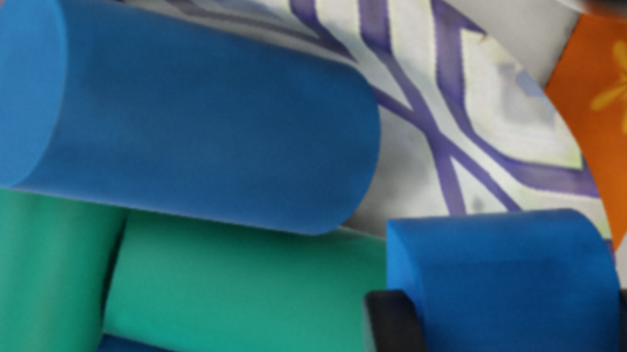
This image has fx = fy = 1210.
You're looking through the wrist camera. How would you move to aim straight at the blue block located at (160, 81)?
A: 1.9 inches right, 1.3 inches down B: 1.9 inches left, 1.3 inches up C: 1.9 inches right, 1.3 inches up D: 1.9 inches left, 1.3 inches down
B
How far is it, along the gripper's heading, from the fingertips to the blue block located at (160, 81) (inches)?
0.7 inches.
